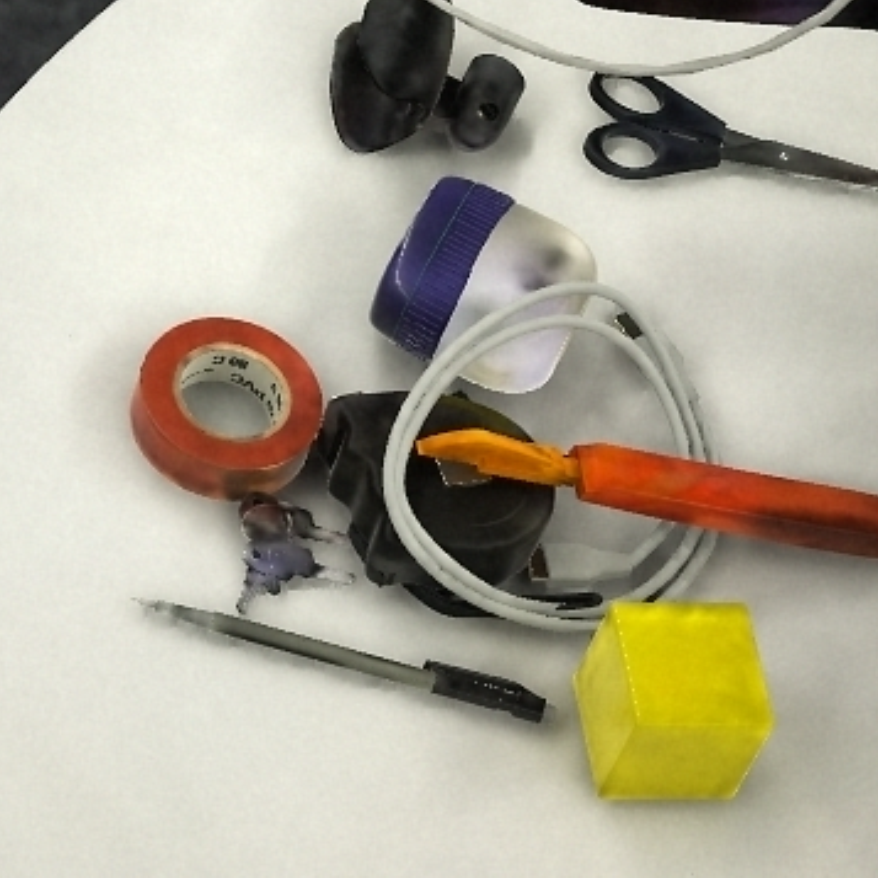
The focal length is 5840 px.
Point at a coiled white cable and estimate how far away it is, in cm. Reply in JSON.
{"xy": [689, 429], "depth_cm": 209.0}
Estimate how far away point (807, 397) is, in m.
2.128
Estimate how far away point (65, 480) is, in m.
2.024
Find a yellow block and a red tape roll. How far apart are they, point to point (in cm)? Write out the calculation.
Yellow block: pixel (692, 719), depth ≈ 196.4 cm
Red tape roll: pixel (242, 473), depth ≈ 202.2 cm
Difference across the image ≈ 17.1 cm
Depth difference = 202.2 - 196.4 = 5.8 cm
Total distance = √(difference across the image² + depth difference²) = √(17.1² + 5.8²) = 18.1 cm
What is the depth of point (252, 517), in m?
2.026
